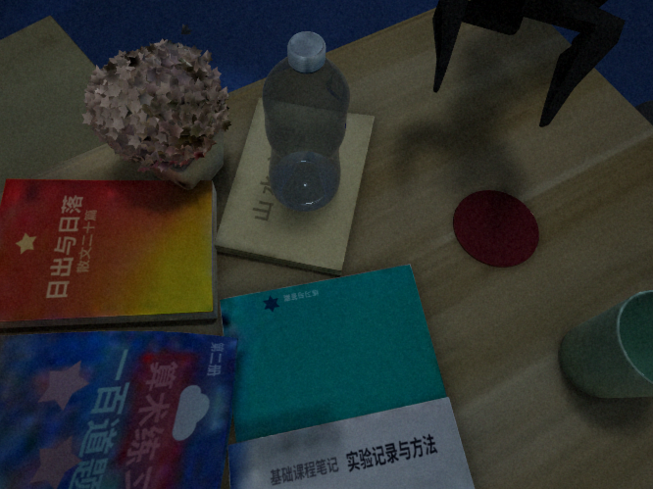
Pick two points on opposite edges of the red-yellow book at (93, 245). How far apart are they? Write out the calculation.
Actual span ≈ 15.2 cm
Edge pixels: (93, 180), (93, 324)
Span in the image = 324 − 180 = 144 px
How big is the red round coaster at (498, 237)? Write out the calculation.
Actual span ≈ 9.2 cm
Edge pixels: (452, 228), (538, 228)
Span in the image = 538 − 452 = 86 px
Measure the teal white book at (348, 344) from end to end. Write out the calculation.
Actual span ≈ 18.5 cm
Edge pixels: (236, 369), (428, 327)
Span in the image = √((428 − 236)² + (369 − 327)²) = 197 px
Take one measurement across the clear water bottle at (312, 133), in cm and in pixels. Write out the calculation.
Actual span ≈ 6.8 cm
Edge pixels: (265, 133), (344, 133)
Span in the image = 344 − 265 = 79 px
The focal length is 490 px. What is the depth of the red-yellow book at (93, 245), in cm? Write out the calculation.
Distance = focal length × actual span / span in the image = 490 × 15.2 / 144 = 51.7 cm
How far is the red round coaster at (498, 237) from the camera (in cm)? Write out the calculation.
Distance = focal length × actual span / span in the image = 490 × 9.2 / 86 = 52.4 cm
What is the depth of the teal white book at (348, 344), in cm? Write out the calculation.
Distance = focal length × actual span / span in the image = 490 × 18.5 / 197 = 46.0 cm
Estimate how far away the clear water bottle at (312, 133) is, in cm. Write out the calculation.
Distance = focal length × actual span / span in the image = 490 × 6.8 / 79 = 42.2 cm
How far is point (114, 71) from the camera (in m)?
0.421
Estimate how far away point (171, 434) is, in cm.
41.8
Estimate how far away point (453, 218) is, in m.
0.536
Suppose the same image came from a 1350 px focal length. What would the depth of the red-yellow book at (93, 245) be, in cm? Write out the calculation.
Distance = focal length × actual span / span in the image = 1350 × 15.2 / 144 = 142.5 cm
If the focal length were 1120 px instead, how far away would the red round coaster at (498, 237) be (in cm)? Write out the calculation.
Distance = focal length × actual span / span in the image = 1120 × 9.2 / 86 = 119.8 cm
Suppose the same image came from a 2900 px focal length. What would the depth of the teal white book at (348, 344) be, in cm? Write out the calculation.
Distance = focal length × actual span / span in the image = 2900 × 18.5 / 197 = 272.3 cm
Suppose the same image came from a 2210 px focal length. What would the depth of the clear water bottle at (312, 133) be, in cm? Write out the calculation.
Distance = focal length × actual span / span in the image = 2210 × 6.8 / 79 = 190.2 cm
